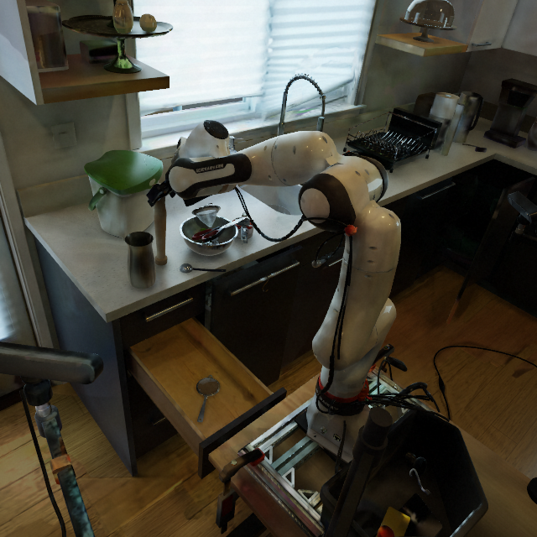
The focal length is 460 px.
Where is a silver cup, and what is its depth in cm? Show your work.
Pixel: (145, 268)
Edges: (138, 231), (142, 288)
Apparent size = sqrt((142 - 138)^2 + (288 - 231)^2) = 57 px
Physical size ≈ 17.2 cm
Distance from the camera = focal length * physical size / apparent size = 460 * 17.2 / 57 = 138.8 cm
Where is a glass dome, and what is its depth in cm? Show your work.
Pixel: (444, 8)
Edges: (407, 10), (454, 14)
Apparent size = sqrt((454 - 407)^2 + (14 - 10)^2) = 47 px
Physical size ≈ 23.7 cm
Distance from the camera = focal length * physical size / apparent size = 460 * 23.7 / 47 = 232.0 cm
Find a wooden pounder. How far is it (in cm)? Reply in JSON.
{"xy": [159, 213], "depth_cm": 139.9}
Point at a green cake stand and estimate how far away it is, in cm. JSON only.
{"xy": [99, 21], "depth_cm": 141.1}
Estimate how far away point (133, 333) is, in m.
1.452
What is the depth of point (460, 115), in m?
2.467
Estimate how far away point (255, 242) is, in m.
1.684
